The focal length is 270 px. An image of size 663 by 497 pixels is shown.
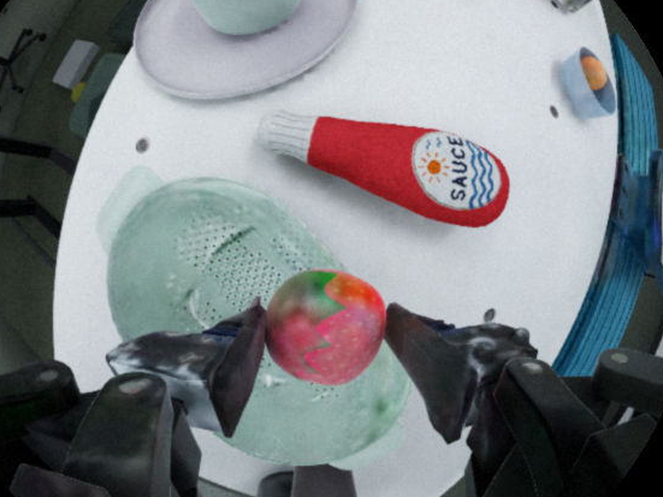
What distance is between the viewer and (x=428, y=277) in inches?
10.64

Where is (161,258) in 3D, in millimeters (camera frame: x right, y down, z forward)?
(-159, 10, 217)

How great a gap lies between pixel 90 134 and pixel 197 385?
0.372 meters

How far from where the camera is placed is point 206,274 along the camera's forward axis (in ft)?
0.812

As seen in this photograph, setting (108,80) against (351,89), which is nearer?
(351,89)

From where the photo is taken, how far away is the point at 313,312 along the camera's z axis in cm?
8.5

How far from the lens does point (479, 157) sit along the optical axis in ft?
0.599

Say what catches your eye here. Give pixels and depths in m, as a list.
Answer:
- plush ketchup bottle (457,172): 0.182 m
- red fruit (308,347): 0.083 m
- blue-grey bowl (576,98): 0.233 m

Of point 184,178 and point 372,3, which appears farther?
point 372,3

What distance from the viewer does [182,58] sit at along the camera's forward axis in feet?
0.699

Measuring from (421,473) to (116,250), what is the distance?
517mm

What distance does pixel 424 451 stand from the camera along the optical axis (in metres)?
0.311

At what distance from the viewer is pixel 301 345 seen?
0.271 feet

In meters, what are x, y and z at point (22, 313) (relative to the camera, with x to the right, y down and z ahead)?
(-1.813, 0.402, 0.771)

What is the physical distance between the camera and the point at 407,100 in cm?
24.4

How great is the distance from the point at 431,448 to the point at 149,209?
465 mm

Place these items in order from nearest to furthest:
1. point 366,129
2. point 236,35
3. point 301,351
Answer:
point 301,351 < point 366,129 < point 236,35

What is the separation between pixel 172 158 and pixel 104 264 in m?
0.159
